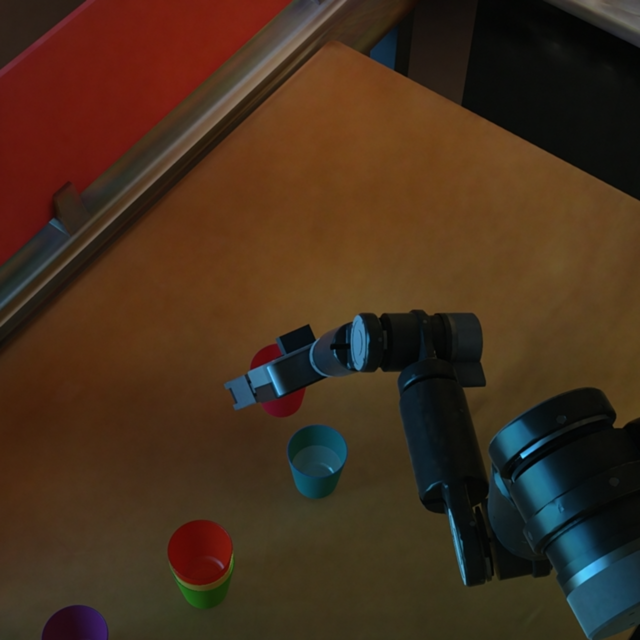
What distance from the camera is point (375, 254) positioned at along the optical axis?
6.450 feet

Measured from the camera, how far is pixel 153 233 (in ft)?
6.493

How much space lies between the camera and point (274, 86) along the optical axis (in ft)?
7.173

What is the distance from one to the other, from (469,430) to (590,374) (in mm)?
677

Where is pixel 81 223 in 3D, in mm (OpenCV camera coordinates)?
(-350, -141, 1913)

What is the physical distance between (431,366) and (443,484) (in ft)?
0.428

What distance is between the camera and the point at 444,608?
1650 millimetres

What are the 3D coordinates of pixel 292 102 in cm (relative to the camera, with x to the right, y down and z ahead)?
(-4.5, -35.7, 213.9)

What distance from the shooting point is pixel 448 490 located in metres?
1.177

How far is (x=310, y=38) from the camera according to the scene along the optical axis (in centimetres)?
220.6

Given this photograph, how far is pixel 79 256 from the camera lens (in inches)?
76.24

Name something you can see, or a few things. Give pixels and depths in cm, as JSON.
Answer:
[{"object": "teal plastic cup", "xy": [317, 457], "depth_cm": 172.3}, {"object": "green plastic cup", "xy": [208, 595], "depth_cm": 158.2}, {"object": "red plastic cup", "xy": [201, 561], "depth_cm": 163.7}]

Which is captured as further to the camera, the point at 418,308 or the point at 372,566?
the point at 418,308

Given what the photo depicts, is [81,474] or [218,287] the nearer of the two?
[81,474]

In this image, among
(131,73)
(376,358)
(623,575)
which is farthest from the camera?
(131,73)

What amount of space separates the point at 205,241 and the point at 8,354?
0.339 metres

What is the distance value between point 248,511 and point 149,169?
575 mm

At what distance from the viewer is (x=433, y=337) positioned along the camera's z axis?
4.228 feet
